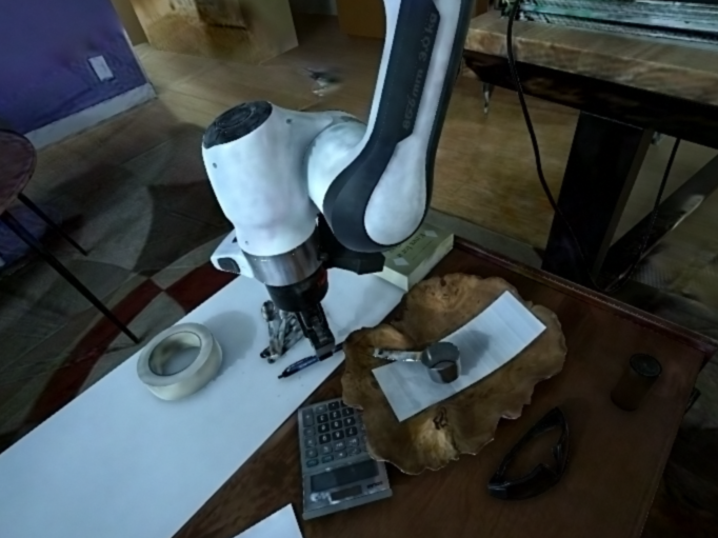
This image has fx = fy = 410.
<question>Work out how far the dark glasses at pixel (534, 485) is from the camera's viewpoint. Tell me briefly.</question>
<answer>Depth: 0.444 metres.</answer>
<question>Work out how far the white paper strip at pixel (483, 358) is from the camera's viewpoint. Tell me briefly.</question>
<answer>Depth: 0.572 metres.</answer>
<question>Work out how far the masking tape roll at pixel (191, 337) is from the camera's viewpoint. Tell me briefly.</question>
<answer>Depth: 0.663 metres.</answer>
